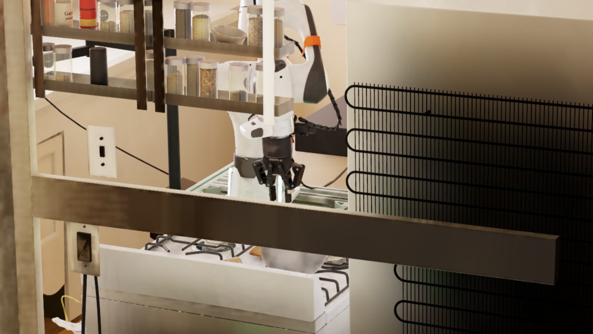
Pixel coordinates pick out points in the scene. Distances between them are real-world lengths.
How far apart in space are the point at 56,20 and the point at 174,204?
1.616ft

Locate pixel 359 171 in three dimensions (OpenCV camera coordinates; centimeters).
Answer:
(13.3, 0.9, 371.0)

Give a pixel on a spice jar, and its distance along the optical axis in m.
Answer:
(238, 94), 3.759 m

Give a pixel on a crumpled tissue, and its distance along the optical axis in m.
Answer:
(63, 324), 4.417 m

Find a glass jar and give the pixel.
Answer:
(66, 73)

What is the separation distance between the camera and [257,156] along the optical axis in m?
4.629

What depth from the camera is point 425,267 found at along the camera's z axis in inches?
143.71

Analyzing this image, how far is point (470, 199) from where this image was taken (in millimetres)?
3614

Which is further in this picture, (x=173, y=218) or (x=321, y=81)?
(x=321, y=81)

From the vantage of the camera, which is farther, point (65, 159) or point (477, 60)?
point (65, 159)

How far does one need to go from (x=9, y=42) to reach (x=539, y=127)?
1.240 m

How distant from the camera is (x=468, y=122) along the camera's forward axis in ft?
11.712

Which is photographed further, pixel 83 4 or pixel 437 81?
pixel 83 4

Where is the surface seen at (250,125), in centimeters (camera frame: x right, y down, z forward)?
(-11.3, -10.2, 427.8)

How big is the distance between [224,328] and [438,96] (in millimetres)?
787

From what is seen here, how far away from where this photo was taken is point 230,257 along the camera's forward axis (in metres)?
4.364

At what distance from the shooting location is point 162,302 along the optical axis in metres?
4.043

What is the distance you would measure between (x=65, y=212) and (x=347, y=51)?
2.614 ft

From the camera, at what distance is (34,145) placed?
4021 mm

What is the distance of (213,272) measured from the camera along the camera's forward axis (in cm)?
395.6
